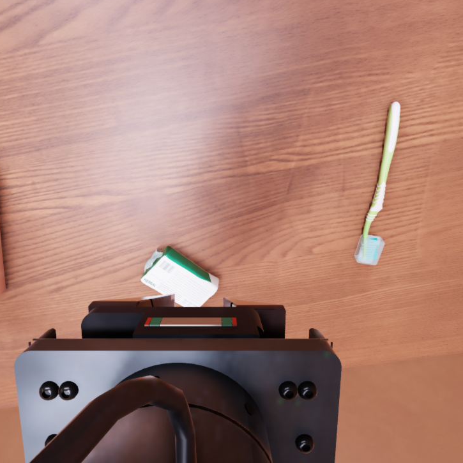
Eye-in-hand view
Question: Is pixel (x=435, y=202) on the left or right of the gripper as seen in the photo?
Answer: right

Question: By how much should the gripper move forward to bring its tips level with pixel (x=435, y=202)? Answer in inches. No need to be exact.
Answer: 6 in

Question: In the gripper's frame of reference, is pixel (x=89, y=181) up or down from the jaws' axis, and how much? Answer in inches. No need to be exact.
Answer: 3 in up

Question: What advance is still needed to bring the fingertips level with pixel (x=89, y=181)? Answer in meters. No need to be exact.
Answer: 0.13 m

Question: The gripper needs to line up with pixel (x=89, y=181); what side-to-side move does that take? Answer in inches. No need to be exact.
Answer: 5 in left

